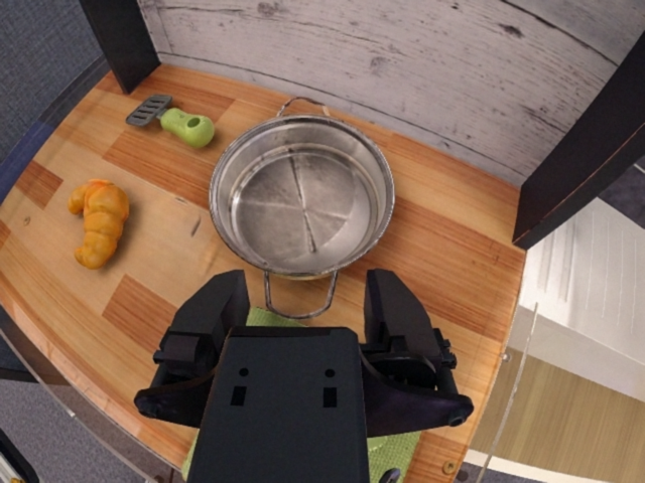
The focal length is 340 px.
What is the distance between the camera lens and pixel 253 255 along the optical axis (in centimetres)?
18.1

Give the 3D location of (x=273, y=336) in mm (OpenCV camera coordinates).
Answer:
(-10, 20, 66)

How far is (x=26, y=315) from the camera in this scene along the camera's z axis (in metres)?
0.162

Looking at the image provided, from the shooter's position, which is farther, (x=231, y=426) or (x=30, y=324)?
(x=30, y=324)

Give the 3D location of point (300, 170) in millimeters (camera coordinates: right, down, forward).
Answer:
(-13, -44, 203)

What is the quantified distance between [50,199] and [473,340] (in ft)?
0.999

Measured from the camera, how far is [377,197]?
0.632 feet

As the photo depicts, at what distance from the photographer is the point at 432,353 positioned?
3.54 inches

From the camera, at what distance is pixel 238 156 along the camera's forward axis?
0.184m

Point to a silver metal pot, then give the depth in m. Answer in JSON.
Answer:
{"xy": [333, 188], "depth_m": 0.198}

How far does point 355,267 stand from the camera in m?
0.180

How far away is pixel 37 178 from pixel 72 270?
0.351 feet

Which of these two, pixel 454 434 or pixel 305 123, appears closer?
pixel 454 434

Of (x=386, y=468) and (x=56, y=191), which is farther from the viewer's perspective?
(x=56, y=191)

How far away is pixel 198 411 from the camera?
8.2 cm

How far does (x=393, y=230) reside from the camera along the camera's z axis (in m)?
0.189

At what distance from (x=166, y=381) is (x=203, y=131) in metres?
0.161

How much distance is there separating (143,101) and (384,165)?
0.205 metres

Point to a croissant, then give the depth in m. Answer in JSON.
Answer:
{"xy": [100, 208], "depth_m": 0.166}
